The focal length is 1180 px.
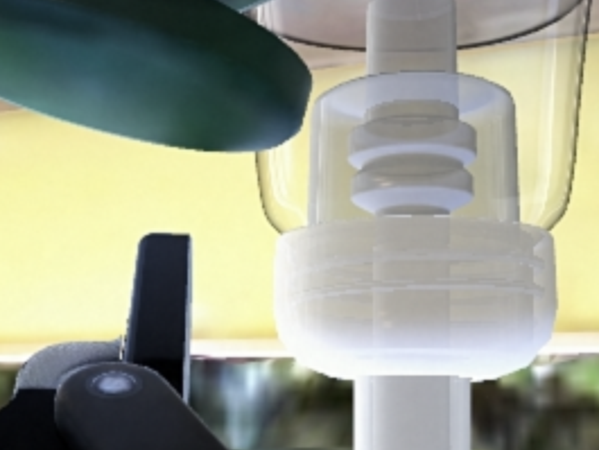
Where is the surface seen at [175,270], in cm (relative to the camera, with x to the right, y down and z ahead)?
(-1.6, 0.6, 14.7)

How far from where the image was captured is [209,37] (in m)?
0.066

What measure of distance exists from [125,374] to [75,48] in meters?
0.056

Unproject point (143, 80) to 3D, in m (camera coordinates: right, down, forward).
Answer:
(-0.009, -0.009, 0.072)

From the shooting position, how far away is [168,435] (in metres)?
0.109

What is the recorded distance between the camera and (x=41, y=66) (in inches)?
2.91

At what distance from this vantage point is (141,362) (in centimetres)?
12.7

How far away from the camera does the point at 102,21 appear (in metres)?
0.065

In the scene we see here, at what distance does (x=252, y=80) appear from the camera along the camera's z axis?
0.226ft

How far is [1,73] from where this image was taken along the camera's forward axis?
0.078 metres

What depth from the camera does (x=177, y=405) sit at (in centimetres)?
11.4

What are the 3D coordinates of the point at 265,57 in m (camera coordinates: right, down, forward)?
(-0.002, -0.010, 0.069)

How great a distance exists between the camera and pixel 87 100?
0.079 m
